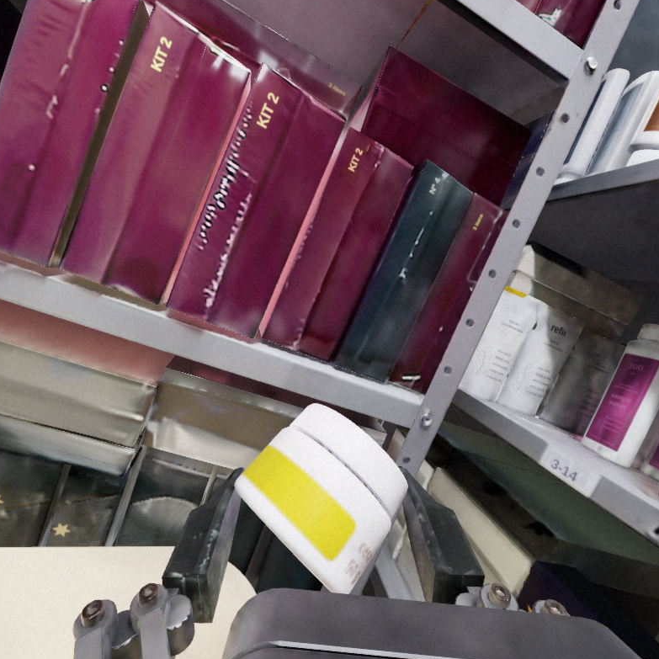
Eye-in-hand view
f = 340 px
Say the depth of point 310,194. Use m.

Somewhere near 0.293 metres.

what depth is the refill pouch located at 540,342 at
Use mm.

Maybe 597 millimetres.

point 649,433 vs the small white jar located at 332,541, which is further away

I think point 649,433.

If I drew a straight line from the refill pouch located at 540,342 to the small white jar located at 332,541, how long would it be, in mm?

598 millimetres or so.

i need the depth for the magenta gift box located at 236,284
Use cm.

Roughly 28.9 centimetres from the viewpoint.

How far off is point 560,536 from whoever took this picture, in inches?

It's roughly 17.9 inches from the lens.

